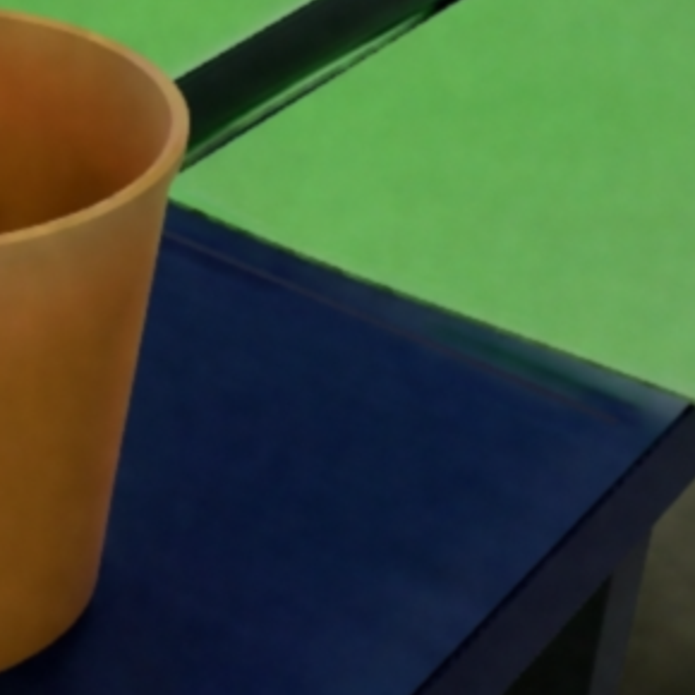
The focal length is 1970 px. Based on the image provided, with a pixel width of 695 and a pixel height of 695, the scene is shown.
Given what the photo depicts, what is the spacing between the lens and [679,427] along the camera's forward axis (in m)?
0.559

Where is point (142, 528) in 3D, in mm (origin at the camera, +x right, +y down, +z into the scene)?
(-51, 45, 493)

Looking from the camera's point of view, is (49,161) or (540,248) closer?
(49,161)

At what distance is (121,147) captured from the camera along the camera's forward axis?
0.441 meters

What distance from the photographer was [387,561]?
1.612 feet

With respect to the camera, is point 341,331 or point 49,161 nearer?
point 49,161

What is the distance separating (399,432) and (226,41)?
0.251 metres

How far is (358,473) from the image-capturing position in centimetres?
52.1

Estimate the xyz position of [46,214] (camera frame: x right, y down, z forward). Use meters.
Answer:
(-0.071, -0.031, 0.463)

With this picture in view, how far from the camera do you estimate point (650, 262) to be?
0.625m

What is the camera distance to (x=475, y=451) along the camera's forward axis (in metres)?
0.534

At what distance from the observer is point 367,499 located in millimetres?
512

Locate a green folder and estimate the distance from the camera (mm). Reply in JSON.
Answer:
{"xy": [643, 135], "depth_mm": 701}

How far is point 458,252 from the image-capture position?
619 mm

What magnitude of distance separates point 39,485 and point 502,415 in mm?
176

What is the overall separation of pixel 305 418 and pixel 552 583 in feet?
0.268

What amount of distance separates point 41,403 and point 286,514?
122 millimetres
